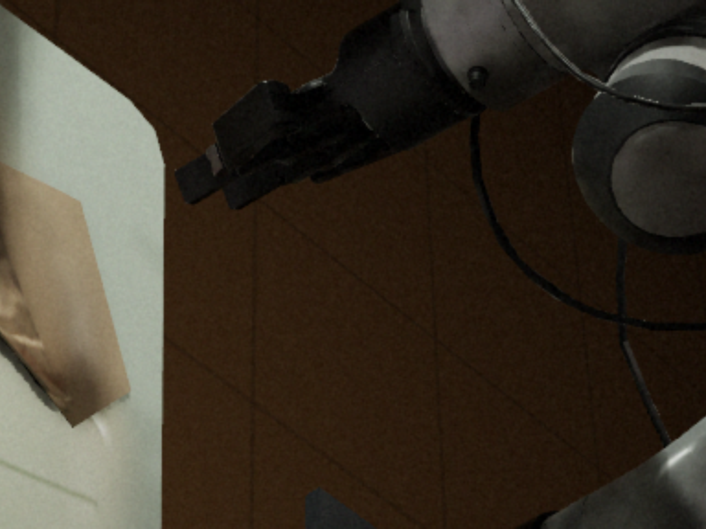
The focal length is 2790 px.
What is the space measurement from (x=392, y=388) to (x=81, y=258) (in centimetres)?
183.9

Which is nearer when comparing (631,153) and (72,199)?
(631,153)

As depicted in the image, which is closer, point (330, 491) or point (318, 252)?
point (330, 491)

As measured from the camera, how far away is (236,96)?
358.6cm

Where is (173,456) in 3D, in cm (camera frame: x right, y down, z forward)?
(-19.7, 21.1, 306.0)

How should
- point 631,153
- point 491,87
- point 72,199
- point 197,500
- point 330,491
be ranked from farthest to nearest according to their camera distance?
point 330,491 > point 197,500 > point 72,199 > point 491,87 > point 631,153

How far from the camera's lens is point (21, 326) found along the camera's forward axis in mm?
1608

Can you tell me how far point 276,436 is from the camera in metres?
3.249

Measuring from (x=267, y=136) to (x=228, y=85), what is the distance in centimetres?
206.8

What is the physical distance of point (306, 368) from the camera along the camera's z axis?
11.090 ft

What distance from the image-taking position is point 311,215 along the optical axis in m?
3.584

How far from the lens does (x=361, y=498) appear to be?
332.8cm

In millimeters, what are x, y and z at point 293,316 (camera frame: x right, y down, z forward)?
(-73, 64, 3418)

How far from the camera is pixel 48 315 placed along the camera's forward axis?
163.7 cm

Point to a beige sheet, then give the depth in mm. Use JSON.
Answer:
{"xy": [41, 245], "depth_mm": 1672}

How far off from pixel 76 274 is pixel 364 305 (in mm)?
1896

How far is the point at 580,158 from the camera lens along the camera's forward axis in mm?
1428

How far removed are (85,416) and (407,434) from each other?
6.180 feet
